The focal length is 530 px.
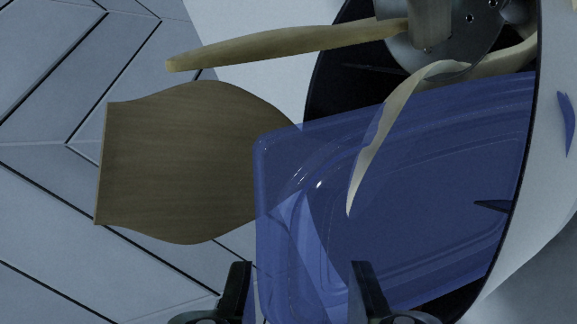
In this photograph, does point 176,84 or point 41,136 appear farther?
point 176,84

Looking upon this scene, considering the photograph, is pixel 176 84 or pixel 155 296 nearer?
pixel 155 296

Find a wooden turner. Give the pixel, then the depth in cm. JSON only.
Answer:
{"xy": [181, 161], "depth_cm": 20.5}

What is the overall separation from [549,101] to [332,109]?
11.3 cm

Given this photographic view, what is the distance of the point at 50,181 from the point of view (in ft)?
1.272

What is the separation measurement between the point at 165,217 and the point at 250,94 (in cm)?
6.1

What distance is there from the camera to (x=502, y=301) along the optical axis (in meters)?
0.379

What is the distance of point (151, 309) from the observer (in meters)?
0.385

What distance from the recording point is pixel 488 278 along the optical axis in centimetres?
22.8

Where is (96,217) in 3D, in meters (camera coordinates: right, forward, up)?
(-0.066, 0.183, -0.019)

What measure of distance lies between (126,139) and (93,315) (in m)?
0.215

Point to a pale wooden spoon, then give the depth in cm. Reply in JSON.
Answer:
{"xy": [290, 43], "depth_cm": 14.7}

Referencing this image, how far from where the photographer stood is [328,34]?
0.519 ft

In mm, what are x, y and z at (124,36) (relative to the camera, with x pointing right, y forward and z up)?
(-159, 517, 122)

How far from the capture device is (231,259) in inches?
17.89

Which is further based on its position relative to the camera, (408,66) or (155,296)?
(155,296)

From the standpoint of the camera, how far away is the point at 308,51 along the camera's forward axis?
0.492 ft

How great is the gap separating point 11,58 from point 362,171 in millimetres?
349

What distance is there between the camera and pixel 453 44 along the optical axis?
222 millimetres
